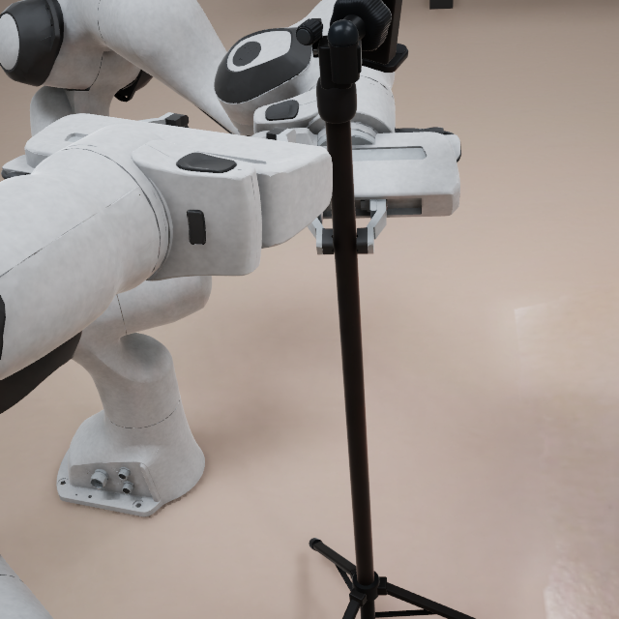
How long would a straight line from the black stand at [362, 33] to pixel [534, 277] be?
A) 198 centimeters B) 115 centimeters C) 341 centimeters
B
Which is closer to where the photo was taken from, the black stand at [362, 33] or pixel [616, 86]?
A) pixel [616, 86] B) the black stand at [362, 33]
B
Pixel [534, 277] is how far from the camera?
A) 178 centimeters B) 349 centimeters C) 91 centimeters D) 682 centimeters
A
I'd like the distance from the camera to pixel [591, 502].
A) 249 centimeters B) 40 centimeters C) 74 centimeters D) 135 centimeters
D
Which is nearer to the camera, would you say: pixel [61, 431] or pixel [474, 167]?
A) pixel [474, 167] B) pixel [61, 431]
B
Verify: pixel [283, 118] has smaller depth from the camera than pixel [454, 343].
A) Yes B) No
A
